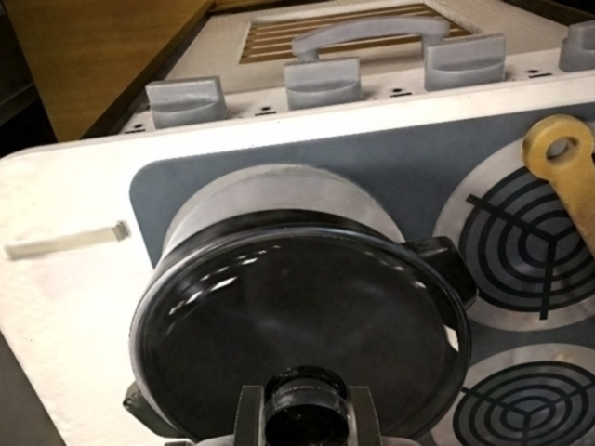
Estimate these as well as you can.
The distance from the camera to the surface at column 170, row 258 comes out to 185mm.
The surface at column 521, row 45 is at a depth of 334mm.
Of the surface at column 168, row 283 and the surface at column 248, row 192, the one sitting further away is the surface at column 248, row 192.
